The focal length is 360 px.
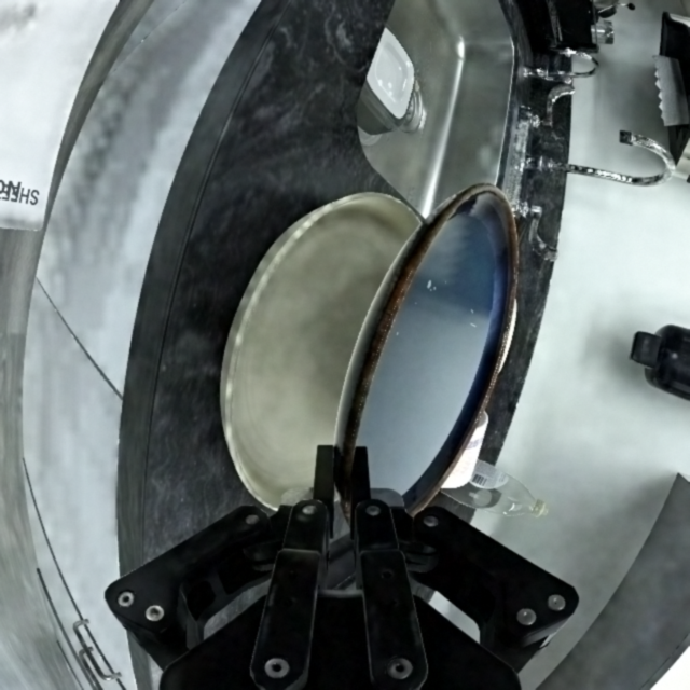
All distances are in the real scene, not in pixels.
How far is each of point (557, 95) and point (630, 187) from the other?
0.23m

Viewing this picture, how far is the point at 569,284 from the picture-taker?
22.56 inches

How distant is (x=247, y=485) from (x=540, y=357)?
0.59 metres

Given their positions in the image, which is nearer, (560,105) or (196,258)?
(196,258)

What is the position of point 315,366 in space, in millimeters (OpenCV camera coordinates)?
(-20, 14, 241)

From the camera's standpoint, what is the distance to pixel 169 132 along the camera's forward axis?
0.20m

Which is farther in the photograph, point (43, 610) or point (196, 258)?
point (43, 610)

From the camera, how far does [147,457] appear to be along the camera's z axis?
16.0 cm

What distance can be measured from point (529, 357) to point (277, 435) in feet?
1.73

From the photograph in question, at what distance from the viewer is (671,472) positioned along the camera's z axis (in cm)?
42.7

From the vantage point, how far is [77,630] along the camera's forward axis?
0.927 feet

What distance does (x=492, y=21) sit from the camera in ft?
1.48

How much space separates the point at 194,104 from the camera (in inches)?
7.43

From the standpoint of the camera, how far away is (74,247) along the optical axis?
331mm

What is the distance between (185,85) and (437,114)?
52.1 centimetres

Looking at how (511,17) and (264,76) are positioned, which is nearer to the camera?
(264,76)

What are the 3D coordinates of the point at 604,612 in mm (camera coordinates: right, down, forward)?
(507, 524, 430)
